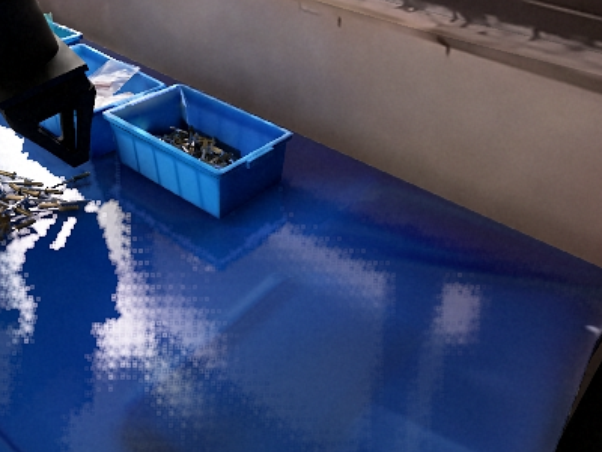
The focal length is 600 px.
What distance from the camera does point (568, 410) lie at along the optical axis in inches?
15.07

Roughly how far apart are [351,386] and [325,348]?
3.3cm

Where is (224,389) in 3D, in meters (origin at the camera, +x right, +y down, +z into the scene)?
(-0.046, 0.099, 0.383)

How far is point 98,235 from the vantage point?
489 millimetres

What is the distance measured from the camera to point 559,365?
0.41m

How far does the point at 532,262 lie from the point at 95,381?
340 mm

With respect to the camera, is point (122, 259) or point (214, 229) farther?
point (214, 229)

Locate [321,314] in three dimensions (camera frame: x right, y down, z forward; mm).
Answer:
(15, 61, 436)

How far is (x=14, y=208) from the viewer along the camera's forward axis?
49.2 centimetres

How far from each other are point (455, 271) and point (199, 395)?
22.0 cm

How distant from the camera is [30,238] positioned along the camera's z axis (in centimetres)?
48.2

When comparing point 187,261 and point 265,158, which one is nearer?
point 187,261

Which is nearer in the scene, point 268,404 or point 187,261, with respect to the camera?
point 268,404

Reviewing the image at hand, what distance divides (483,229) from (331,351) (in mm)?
198

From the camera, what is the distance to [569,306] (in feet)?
1.49

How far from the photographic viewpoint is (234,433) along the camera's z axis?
0.36m

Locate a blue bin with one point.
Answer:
(164, 160)

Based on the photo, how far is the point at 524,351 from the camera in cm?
41.8
